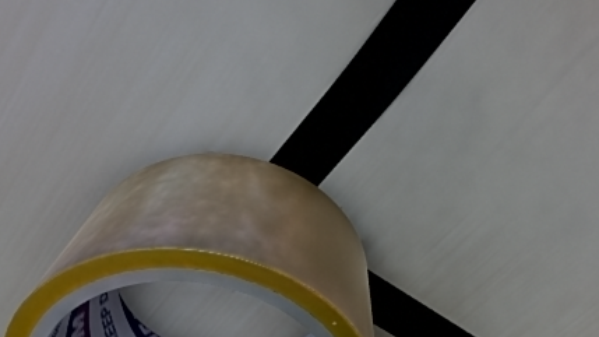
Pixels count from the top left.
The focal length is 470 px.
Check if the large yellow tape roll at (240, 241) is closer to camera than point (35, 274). Yes.
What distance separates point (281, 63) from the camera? 12.8 centimeters.
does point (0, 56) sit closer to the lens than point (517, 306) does Yes.
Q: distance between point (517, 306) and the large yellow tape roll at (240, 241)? 11.0 centimeters.
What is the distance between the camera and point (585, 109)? 12.9 centimeters.
